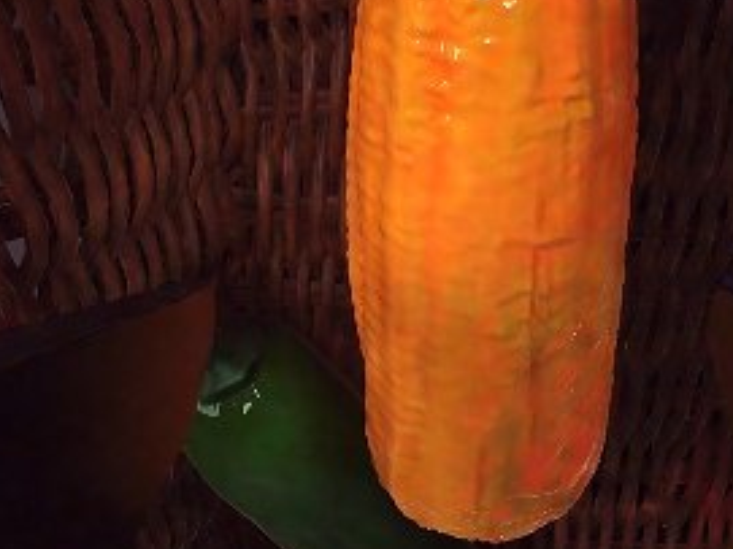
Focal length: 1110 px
At what distance from the camera does the yellow vegetable seen at column 547, row 25 appear (cm)?
=> 14.5 cm.
Give me the depth of the surface at column 447, row 123. Answer in cm.
=> 15.2 cm.
What is the depth value of the surface at column 415, row 85 (cm)?
=> 15.2 cm.
What depth does the camera see the surface at column 466, row 474 at (cm)?
=> 18.4 cm.
Where along the depth axis is the surface at column 731, row 477, counting from the camera (cm)?
=> 24.6 cm.
what is distance between the surface at column 415, row 85 and the yellow vegetable seen at column 547, row 25
Answer in cm.
=> 2.0 cm.
In the actual world, the surface at column 731, row 477 is how far from the surface at column 447, row 123 (cm)?
=> 13.5 cm.
how far is it the surface at column 469, row 247 to the surface at column 434, row 255
Answer in cm.
=> 0.6 cm.
